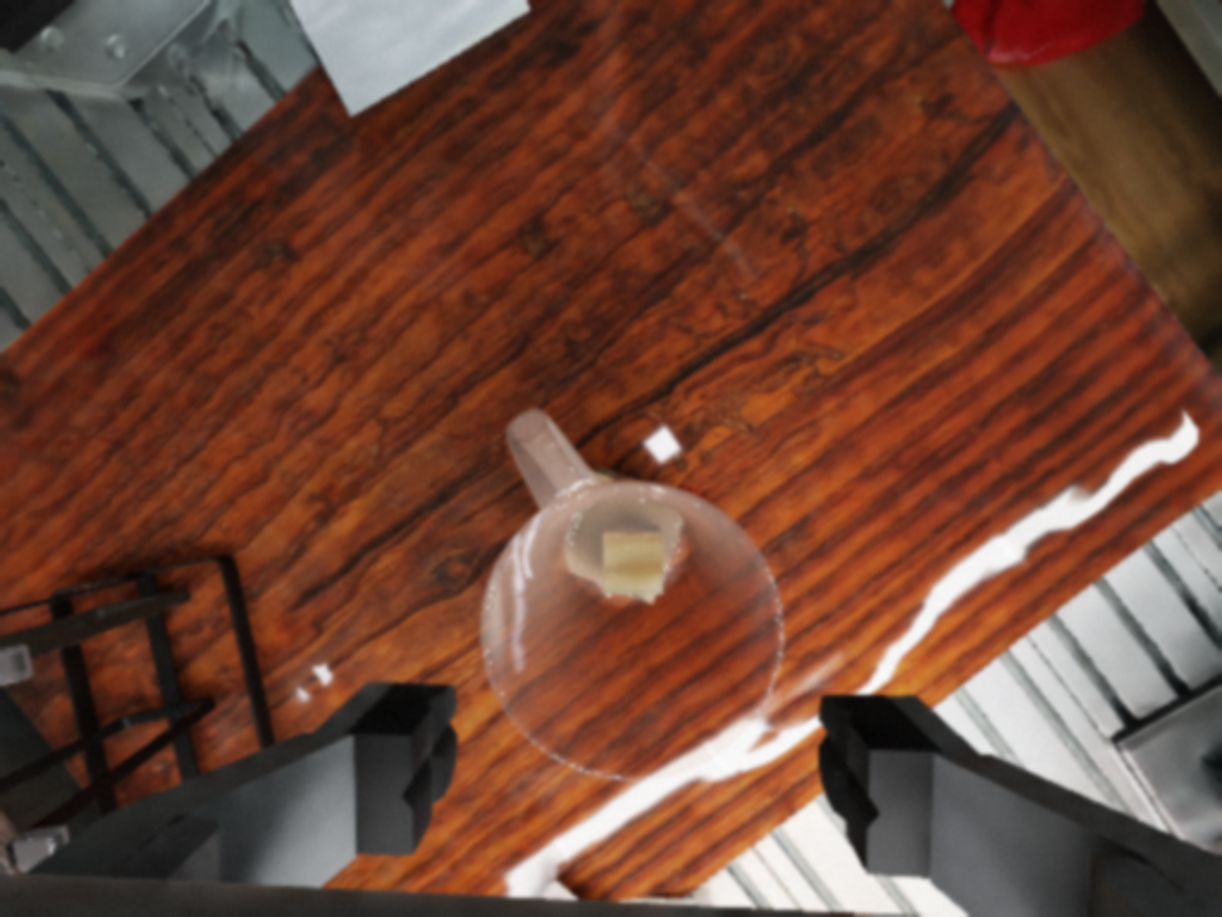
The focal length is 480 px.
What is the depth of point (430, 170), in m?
0.325
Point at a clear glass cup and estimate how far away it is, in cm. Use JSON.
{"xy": [547, 598], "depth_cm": 20.2}
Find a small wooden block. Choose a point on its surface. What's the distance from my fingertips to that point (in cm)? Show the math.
Where the fingertips would meet: pixel (634, 723), depth ≈ 8.5 cm
Small wooden block: pixel (624, 559), depth ≈ 23.7 cm
Forward = object depth − fingertip depth = 23.7 − 8.5 = 15.2 cm
Right of the fingertips ≈ 0.2 cm
Down from the fingertips ≈ 0.3 cm
Total distance = √(forward² + right² + down²) = √(15.2² + 0.2² + 0.3²) = 15.2 cm
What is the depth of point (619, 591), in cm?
23.7
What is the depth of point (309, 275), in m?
0.330
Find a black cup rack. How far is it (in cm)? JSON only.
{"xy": [63, 622], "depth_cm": 31.0}
